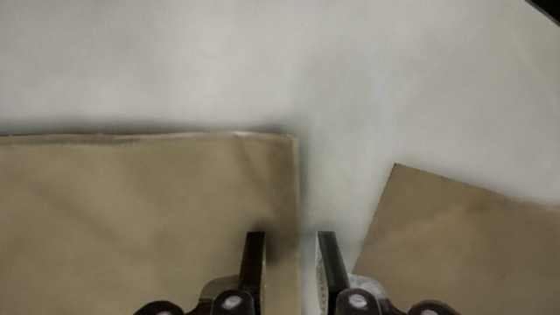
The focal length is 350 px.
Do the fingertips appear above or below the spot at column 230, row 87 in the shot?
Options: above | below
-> below
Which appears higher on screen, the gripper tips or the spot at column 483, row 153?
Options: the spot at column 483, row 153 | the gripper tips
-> the spot at column 483, row 153
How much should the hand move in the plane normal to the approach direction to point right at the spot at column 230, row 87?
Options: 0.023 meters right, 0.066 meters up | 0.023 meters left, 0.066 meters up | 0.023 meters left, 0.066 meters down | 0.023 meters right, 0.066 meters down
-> 0.023 meters left, 0.066 meters up
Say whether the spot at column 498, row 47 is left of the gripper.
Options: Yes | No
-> No
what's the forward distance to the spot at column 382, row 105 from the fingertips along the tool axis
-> 0.005 meters
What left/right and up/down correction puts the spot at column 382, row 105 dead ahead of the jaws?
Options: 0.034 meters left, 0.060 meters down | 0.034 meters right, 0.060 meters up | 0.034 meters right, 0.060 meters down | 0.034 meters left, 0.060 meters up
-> 0.034 meters right, 0.060 meters up
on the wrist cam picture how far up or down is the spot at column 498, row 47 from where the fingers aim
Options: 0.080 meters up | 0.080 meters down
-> 0.080 meters up
